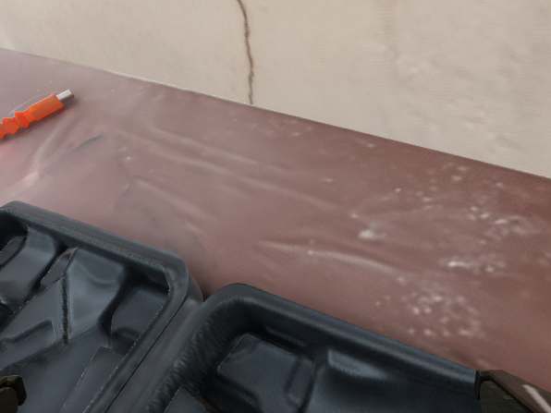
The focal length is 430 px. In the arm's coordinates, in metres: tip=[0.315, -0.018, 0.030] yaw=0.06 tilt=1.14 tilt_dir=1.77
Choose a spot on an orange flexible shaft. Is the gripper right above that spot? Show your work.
Orange flexible shaft: at (15, 123)
Where the gripper would land: below the picture
Gap right in the picture ≈ -0.305 m
Gap up in the picture ≈ 0.315 m
Picture right, in the arm's axes = (cos(yaw), sin(yaw)) = (cos(0.06), sin(0.06)) = (0.998, 0.060)
Picture up, in the arm's axes = (-sin(yaw), cos(yaw)) = (-0.060, 0.998)
Move = gap right × picture right + gap up × picture up = -0.305 × (0.998, 0.060) + 0.315 × (-0.060, 0.998) = (-0.323, 0.296) m
New position = tip + move = (0.315, -0.018) + (-0.323, 0.296) = (-0.008, 0.278) m
Length of the move = √((-0.323)² + 0.296²) = 0.438 m
Lined up (within 0.02 m)? 0.438 ≥ 0.02, so no
